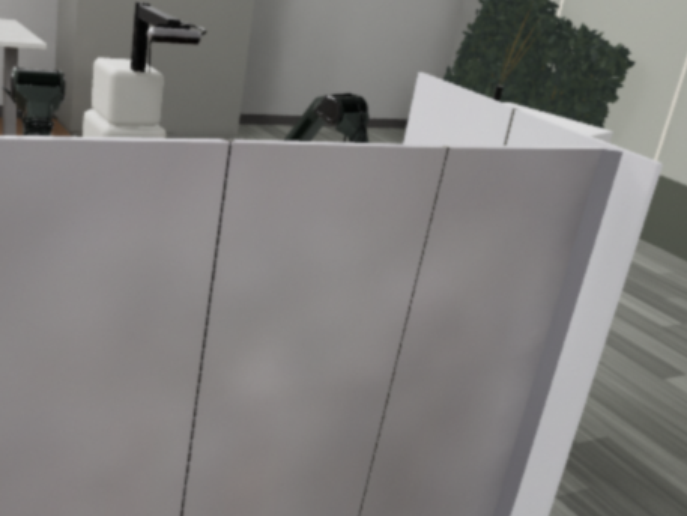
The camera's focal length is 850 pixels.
**What's the distance to the spot at pixel (565, 321) from the camera position?**
1.81 meters

**how far between the spot at pixel (565, 321) and the spot at pixel (298, 408)**
0.63 meters

**please estimate depth for the spot at pixel (140, 334)**
1.30 meters

**Tell me by how much the spot at pixel (581, 224) is farther from the camera than the spot at pixel (151, 232).**
0.49 meters

**Estimate how far the spot at pixel (140, 334) lies from the spot at pixel (555, 149) in the physical scene.**
0.83 meters

